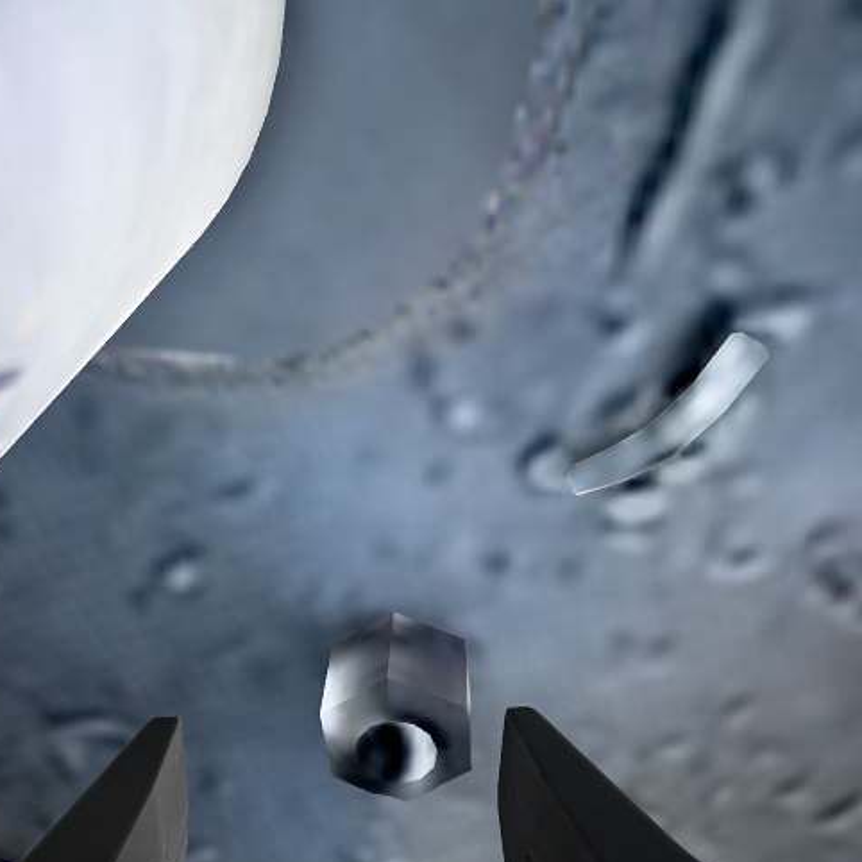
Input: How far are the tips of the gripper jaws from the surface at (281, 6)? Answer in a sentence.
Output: The distance from the fingertips to the surface at (281, 6) is 74 mm.
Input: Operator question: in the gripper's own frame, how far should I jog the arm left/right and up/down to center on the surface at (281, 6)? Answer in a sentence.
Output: Aligning the claw with the surface at (281, 6) in the tool frame takes 3 mm to the left and 74 mm up.
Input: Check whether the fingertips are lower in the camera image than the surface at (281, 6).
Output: Yes.
